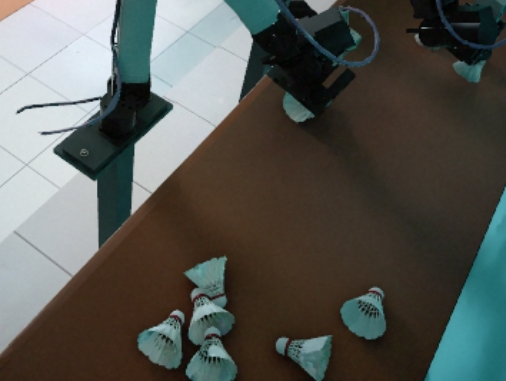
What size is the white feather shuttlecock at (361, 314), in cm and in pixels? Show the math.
Physical span ~ 6.1 cm
Edge pixels: (341, 316), (382, 312)
Apparent span = sqrt((382 - 341)**2 + (316 - 312)**2) = 41 px
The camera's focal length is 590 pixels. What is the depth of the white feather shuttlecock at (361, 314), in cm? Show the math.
Distance from the camera = focal length * physical span / apparent span = 590 * 6.1 / 41 = 87.8 cm
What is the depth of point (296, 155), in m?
1.102
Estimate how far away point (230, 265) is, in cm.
93.8
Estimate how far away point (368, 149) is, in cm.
112.8
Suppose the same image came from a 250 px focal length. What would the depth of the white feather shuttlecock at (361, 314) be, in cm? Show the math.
Distance from the camera = focal length * physical span / apparent span = 250 * 6.1 / 41 = 37.2 cm
